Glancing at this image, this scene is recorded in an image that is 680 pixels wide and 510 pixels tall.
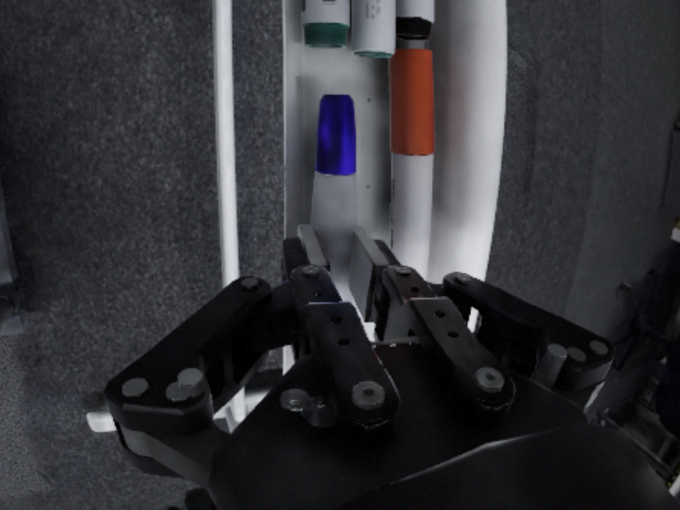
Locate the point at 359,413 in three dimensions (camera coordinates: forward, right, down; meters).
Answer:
(0.071, 0.004, 0.027)

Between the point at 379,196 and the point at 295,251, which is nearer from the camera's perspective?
the point at 295,251

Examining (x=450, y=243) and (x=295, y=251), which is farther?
(x=450, y=243)

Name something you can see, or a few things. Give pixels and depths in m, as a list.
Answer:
- red marker [416, 200]: 0.171 m
- green marker [320, 3]: 0.130 m

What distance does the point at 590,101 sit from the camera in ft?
4.367

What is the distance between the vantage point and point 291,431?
75 millimetres

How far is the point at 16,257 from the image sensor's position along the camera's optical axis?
76.1 centimetres

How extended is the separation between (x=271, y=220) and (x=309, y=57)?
85.1cm

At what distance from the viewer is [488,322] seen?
13.0 centimetres

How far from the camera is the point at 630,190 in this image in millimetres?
1617

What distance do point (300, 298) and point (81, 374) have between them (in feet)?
3.491

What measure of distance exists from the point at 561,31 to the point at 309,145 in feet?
4.742

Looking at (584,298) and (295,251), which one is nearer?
(295,251)

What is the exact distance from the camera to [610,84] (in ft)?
4.461

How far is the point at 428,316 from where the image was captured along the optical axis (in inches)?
4.05

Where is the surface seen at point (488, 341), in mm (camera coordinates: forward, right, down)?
(131, 48, 27)

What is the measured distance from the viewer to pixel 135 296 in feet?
2.995

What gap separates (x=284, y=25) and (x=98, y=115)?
2.623 feet
